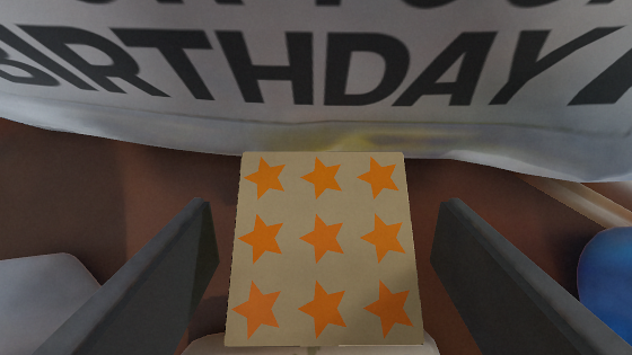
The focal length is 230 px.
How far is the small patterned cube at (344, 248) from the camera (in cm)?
6.8
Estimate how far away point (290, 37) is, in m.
0.050
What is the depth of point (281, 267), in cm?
6.8
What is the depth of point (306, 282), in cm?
6.7
